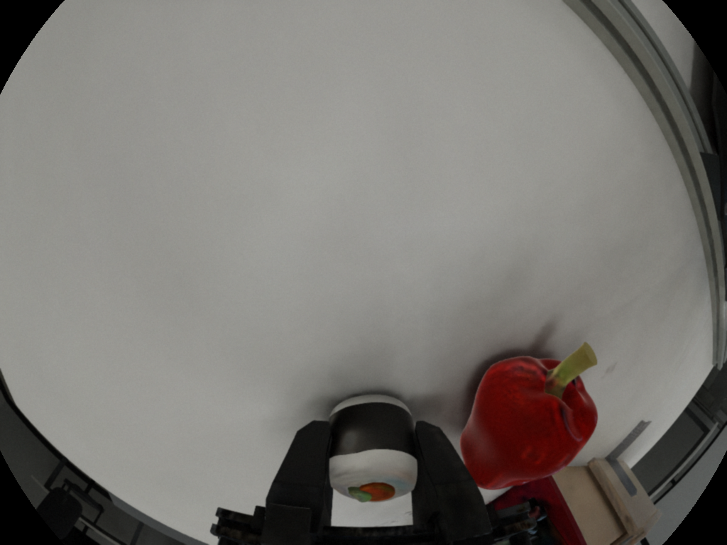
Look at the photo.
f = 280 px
Prompt: Looking at this photo, what's the depth of the red bell pepper at pixel x=537, y=440? Report lengths in inches.
Response: 2.5 inches

Prompt: Estimate the distance that separates the wooden drawer cabinet at pixel x=605, y=472 and the red bell pepper at pixel x=537, y=440. Report lengths in inches.
Response: 8.7 inches

Prompt: how far away is the wooden drawer cabinet at pixel x=605, y=472 from the camera in this shot
Report lengths in inches.
Response: 5.3 inches

Prompt: Say which is nearer to the lens: pixel x=233, y=111 or pixel x=356, y=337.
Response: pixel x=233, y=111

Prompt: Estimate how far from the lens pixel x=343, y=345 is. Report lengths in inches.
Response: 3.8 inches

Prompt: Depth to pixel x=324, y=102, please. Report lengths in inches.
Response: 2.7 inches

Prompt: How far is pixel x=275, y=221 from where the picture was taken? Report lengths in inches.
Response: 3.2 inches

